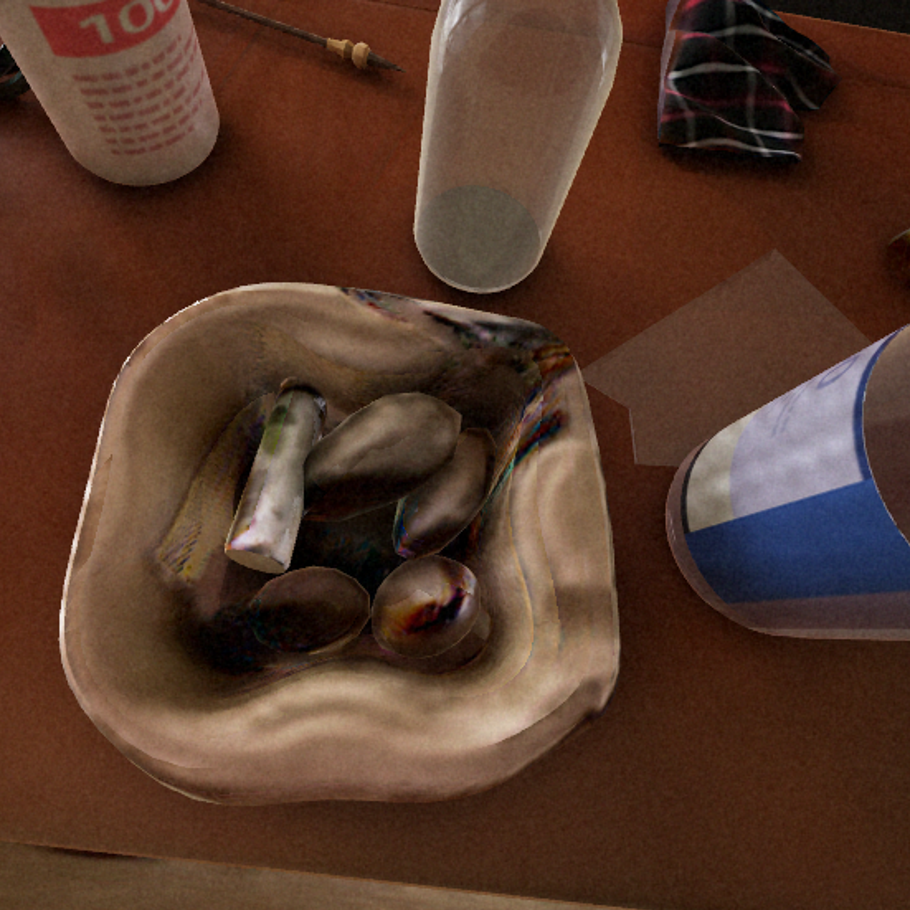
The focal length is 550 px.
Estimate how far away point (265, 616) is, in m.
0.130
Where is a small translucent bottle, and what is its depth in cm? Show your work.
Location: (519, 152)
Edge pixels: (422, 135), (584, 150)
Span in pixels = √((584 - 422)² + (150 - 135)²) = 163 px
Real span ≈ 4.3 cm
Distance = focal length · real span / span in pixels = 550 · 4.3 / 163 = 14.5 cm
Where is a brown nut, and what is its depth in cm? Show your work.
Location: (430, 598)
Edge pixels: (409, 658), (443, 556)
Span in pixels = √((443 - 409)² + (658 - 556)²) = 108 px
Real span ≈ 2.5 cm
Distance = focal length · real span / span in pixels = 550 · 2.5 / 108 = 12.7 cm
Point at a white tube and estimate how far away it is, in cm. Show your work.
Location: (274, 468)
Edge pixels: (253, 465), (303, 482)
Span in pixels = √((303 - 253)² + (482 - 465)²) = 53 px
Real span ≈ 1.2 cm
Distance = focal length · real span / span in pixels = 550 · 1.2 / 53 = 12.5 cm
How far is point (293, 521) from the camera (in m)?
0.123
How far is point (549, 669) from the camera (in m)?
0.111
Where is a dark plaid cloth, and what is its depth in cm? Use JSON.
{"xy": [732, 90], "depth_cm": 21.7}
